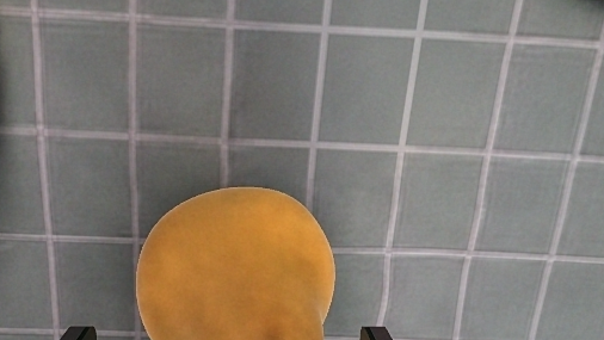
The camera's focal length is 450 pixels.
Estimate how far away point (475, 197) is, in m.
0.205
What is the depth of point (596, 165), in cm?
20.3
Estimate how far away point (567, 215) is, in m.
0.208
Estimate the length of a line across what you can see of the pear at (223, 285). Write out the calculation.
Actual size: about 6.9 cm
Edges: (137, 270), (329, 305)
Size in the image = sqrt((329 - 137)^2 + (305 - 270)^2) = 195 px
